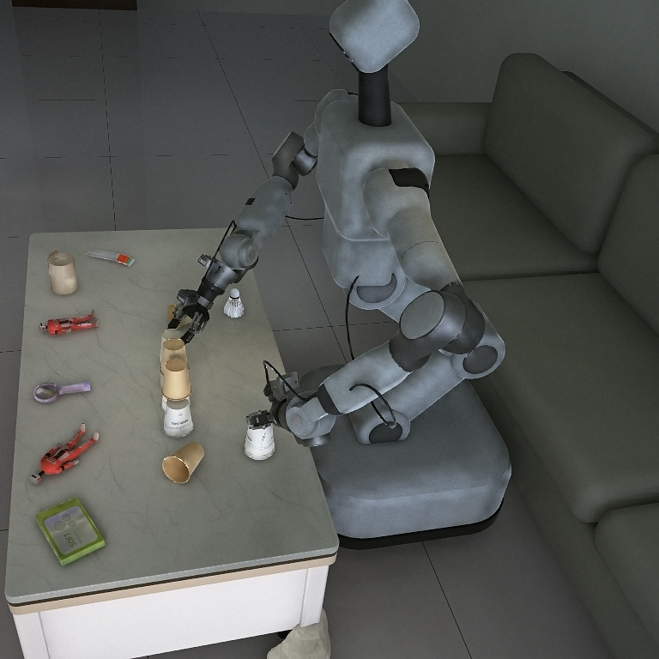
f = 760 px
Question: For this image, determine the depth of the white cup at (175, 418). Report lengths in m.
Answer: About 1.81 m

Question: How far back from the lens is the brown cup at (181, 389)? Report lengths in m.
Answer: About 1.82 m

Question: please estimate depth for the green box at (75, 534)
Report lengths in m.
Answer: About 1.57 m

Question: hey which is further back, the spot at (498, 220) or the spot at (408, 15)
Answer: The spot at (498, 220)

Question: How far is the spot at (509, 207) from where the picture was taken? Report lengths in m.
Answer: About 3.06 m

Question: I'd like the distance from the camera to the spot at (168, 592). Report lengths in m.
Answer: About 1.61 m

